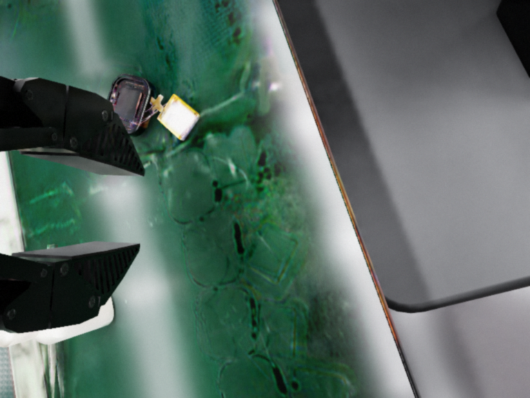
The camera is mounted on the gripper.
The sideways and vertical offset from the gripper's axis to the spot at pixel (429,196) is 12.1 inches right and 1.0 inches up.
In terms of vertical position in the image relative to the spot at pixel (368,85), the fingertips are further down.
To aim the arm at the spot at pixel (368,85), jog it 9.2 inches right and 7.7 inches up.
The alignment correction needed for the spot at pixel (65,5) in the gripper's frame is 4.1 inches left and 7.5 inches up.
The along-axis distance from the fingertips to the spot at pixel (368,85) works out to 12.4 inches.
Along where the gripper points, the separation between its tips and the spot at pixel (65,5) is 4.0 inches.
